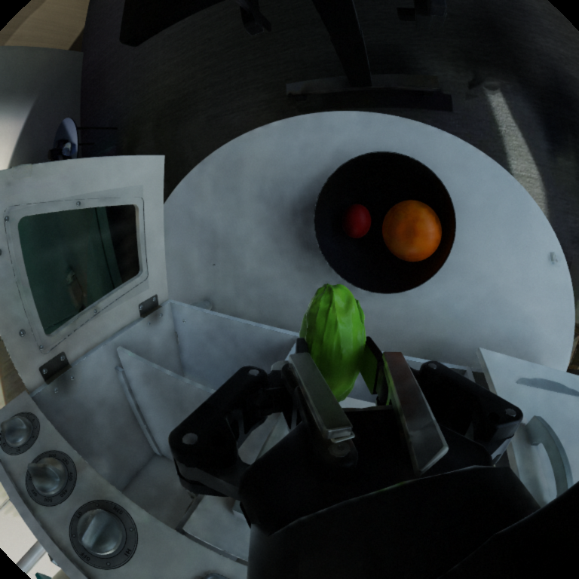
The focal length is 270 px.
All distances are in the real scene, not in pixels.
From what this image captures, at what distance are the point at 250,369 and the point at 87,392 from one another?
1.083 feet

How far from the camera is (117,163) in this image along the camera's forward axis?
271 mm

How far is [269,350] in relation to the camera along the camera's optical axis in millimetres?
400

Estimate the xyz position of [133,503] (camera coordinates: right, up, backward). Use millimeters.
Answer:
(-116, -159, -129)

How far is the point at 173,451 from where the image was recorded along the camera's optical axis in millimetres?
68

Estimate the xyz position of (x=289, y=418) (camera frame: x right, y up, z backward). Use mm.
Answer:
(0, -60, -115)

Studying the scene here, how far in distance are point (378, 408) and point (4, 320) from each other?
1.126 feet

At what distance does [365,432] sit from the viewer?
78mm

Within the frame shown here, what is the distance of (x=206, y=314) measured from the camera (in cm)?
41.8

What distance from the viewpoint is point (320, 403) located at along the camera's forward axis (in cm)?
7.6

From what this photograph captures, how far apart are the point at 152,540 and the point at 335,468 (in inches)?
6.61

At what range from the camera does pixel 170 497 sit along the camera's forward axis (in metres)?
0.347

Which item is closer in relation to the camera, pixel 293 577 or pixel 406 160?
pixel 293 577

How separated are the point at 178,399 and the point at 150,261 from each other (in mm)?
219

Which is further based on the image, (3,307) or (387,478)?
(3,307)

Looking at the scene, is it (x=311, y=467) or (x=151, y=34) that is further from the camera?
(x=151, y=34)

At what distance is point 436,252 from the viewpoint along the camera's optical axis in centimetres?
29.9

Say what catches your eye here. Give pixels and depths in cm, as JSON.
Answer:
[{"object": "toy orange", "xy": [415, 240], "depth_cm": 27.7}]
